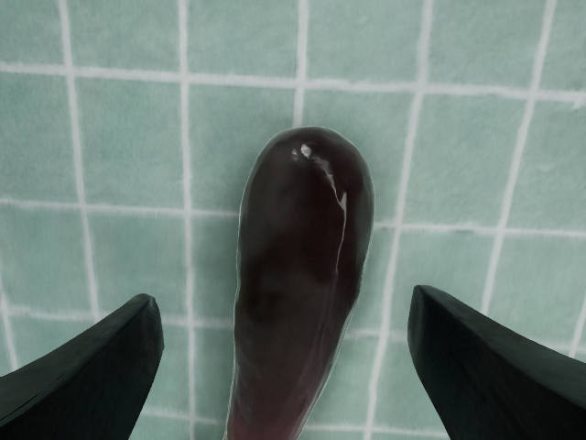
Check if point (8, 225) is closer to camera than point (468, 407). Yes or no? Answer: No.
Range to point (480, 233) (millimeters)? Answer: Roughly 132 mm.
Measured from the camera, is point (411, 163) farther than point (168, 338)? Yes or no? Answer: No.
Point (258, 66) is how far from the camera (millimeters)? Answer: Roughly 119 mm.
